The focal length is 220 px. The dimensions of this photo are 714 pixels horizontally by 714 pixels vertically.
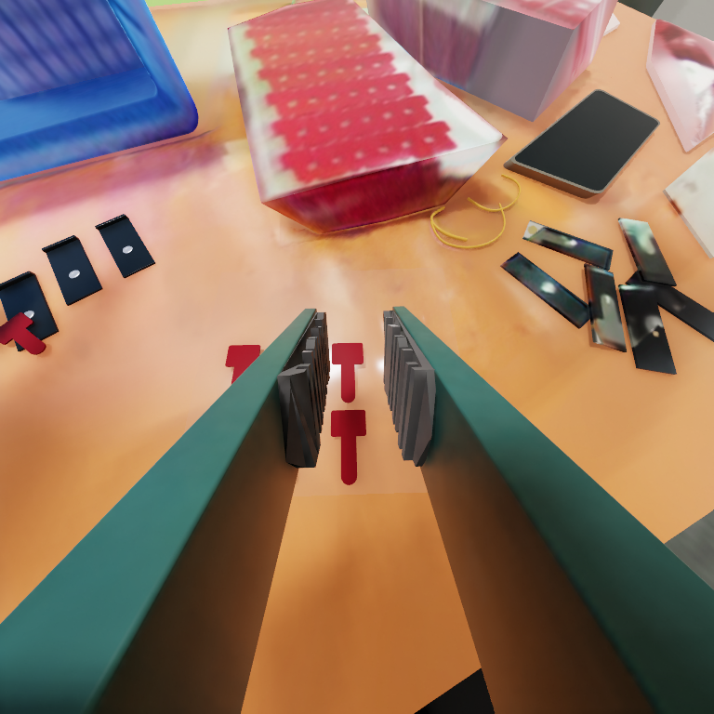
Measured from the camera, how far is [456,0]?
194mm

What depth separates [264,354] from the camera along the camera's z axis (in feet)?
0.144

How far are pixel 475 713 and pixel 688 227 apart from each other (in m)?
0.653

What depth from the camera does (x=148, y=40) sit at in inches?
6.31

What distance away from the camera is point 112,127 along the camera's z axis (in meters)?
0.184

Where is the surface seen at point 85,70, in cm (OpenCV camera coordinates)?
(-27.3, -28.8, 22.1)

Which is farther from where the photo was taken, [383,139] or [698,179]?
[698,179]

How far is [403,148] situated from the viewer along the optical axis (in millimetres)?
151

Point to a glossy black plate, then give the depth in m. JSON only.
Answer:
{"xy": [605, 306], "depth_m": 0.146}

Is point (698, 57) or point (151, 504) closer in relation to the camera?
point (151, 504)

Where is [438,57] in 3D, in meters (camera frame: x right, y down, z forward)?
(0.087, -0.321, 0.236)

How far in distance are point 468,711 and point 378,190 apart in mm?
680

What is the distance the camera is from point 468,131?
0.155 meters

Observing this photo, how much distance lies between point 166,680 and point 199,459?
1.4 centimetres

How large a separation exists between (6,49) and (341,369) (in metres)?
0.421

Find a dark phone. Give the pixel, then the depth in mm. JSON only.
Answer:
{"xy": [594, 142], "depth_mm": 198}

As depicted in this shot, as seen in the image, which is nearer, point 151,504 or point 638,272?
point 151,504

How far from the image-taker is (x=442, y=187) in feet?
0.548

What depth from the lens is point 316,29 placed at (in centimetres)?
21.5
